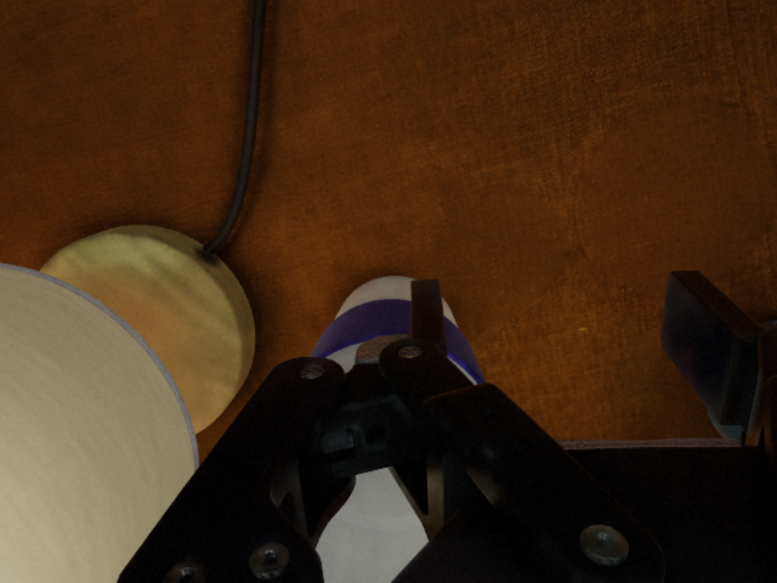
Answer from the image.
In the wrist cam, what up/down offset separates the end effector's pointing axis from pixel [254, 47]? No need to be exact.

6 centimetres up

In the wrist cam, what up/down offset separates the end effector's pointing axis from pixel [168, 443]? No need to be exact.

6 centimetres down

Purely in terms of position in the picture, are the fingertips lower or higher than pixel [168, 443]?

higher

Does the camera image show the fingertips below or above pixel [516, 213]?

below

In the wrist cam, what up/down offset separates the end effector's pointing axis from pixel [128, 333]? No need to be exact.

3 centimetres down

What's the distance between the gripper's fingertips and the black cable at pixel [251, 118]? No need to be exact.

about 20 centimetres

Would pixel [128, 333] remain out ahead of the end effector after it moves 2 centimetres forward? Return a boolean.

true

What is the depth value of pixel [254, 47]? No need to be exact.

about 31 centimetres

